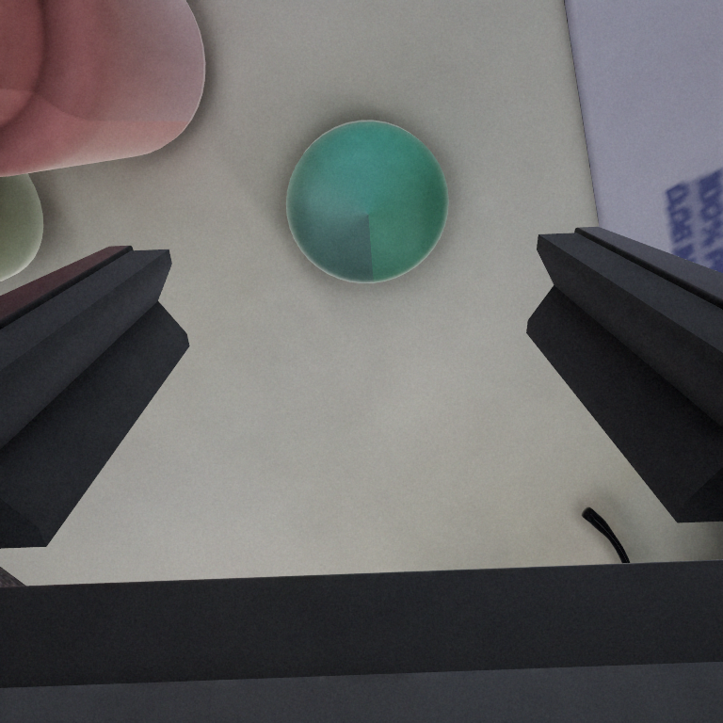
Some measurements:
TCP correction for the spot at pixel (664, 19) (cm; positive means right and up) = (13, 7)
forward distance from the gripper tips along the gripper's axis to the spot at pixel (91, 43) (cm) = 4
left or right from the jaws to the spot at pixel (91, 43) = left
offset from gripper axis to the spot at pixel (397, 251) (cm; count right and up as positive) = (2, -2)
